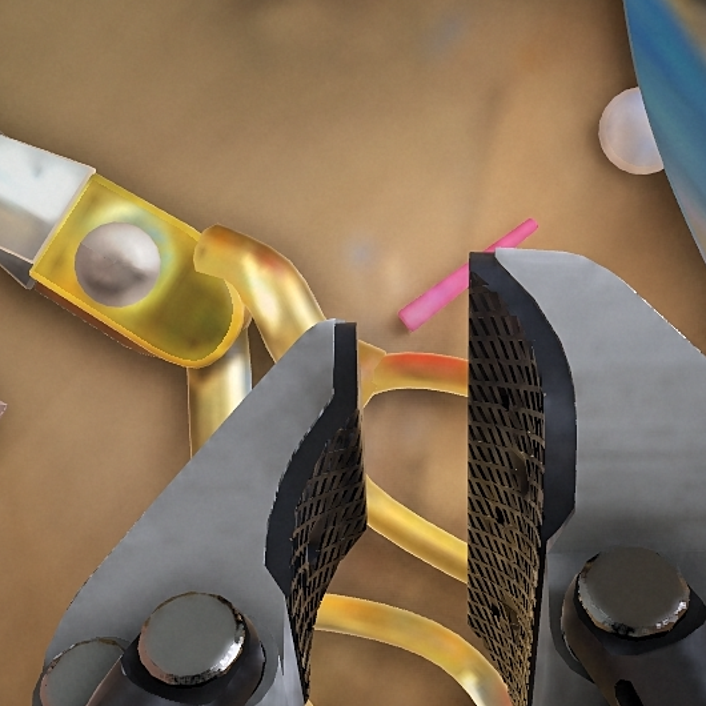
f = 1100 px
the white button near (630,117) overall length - 1.4 cm
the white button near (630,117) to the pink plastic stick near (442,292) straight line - 4.3 cm
